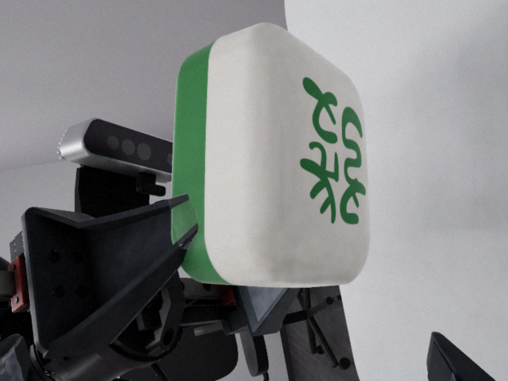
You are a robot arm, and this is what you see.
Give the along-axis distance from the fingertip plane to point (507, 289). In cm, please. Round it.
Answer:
13 centimetres
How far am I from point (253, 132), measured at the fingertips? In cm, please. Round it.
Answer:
8 centimetres
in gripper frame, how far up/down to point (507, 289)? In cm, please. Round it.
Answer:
down 9 centimetres
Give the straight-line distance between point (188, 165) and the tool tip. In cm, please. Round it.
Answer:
9 centimetres
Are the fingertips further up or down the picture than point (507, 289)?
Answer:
down
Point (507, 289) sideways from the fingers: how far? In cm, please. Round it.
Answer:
right 14 centimetres
